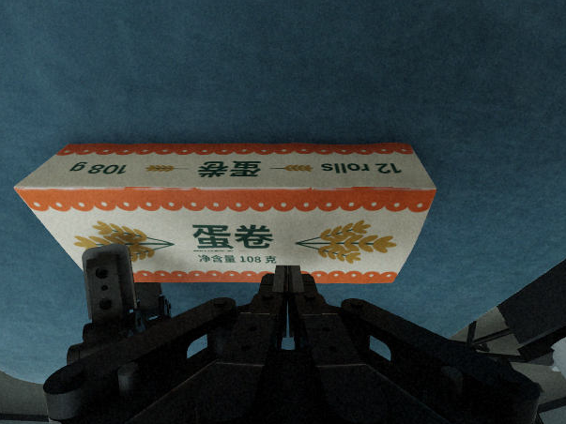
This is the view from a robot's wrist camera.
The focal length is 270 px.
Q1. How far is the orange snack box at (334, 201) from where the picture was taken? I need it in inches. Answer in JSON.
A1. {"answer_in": 5.8}

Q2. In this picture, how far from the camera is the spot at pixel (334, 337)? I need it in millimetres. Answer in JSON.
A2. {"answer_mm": 79}

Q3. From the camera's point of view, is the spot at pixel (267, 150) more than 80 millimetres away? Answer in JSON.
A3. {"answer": true}

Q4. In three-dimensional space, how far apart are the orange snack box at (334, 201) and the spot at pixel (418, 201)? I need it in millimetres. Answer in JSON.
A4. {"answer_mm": 45}

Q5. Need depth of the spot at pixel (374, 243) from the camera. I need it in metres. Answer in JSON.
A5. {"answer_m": 0.172}

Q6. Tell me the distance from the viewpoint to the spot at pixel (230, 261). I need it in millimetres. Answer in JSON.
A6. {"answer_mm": 184}

